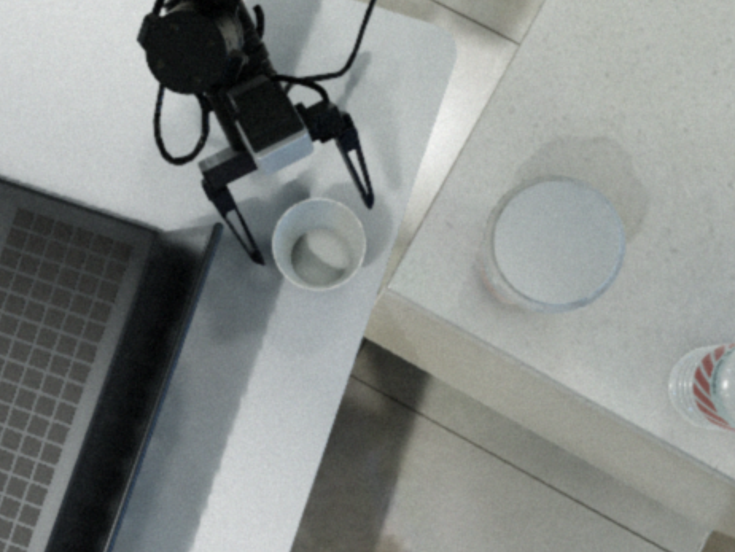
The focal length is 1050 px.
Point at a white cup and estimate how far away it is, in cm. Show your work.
Pixel: (325, 226)
Edge pixels: (277, 265), (361, 223)
Size in pixels = sqrt((361 - 277)^2 + (265 - 223)^2) = 94 px
Real size: about 7.6 cm
Depth = focal length * real size / size in pixels = 1050 * 7.6 / 94 = 84.9 cm
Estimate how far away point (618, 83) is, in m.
0.84
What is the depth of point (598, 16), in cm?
85.0
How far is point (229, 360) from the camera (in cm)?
94.5
